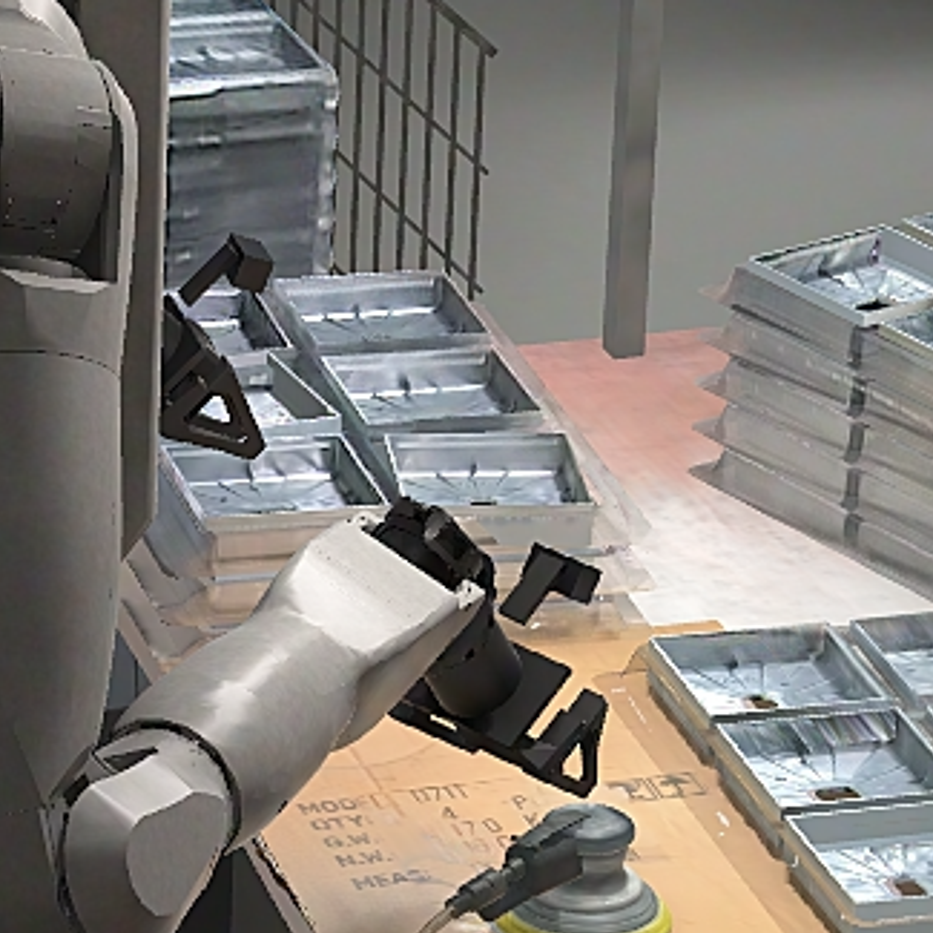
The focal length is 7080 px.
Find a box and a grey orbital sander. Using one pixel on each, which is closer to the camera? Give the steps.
Box: pixel (466, 388), depth: about 516.0 cm
Grey orbital sander: pixel (538, 882), depth: about 448.8 cm
Compare the depths: 448.8 < 516.0
Answer: grey orbital sander
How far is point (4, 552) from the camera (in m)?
3.943
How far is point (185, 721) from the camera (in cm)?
405.7
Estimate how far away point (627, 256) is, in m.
5.421
